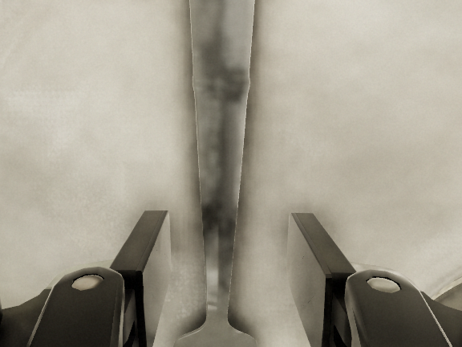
The gripper is lined up with point (64, 114) once it moves 5.1 cm left and 3.7 cm up.
The depth of point (64, 114) is 10.9 cm.
